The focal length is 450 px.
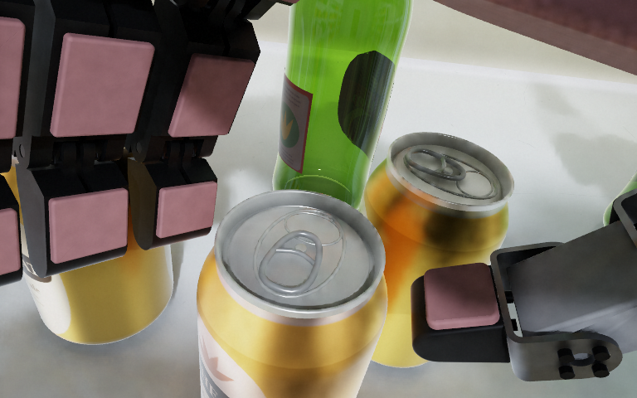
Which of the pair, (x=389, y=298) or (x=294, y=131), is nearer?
(x=389, y=298)

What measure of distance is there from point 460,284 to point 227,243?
0.07m

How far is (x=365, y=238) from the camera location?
156 millimetres

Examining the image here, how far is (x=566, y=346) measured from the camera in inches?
4.62

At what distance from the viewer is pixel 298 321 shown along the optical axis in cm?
12.5

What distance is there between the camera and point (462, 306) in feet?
0.43

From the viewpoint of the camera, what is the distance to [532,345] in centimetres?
11.9

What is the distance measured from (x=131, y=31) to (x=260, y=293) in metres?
0.08

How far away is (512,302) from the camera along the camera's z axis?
0.436 ft

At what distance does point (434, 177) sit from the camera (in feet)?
0.62

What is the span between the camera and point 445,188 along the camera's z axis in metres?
0.18

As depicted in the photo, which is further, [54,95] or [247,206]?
[247,206]

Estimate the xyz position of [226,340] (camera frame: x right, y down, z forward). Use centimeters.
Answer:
(-2.7, 4.2, 13.2)

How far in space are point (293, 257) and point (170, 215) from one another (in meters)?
0.05

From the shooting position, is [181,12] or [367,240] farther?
[367,240]

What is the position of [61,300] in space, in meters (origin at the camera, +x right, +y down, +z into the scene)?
(-0.112, 0.045, 0.196)

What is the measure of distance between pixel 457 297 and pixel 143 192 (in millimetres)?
112
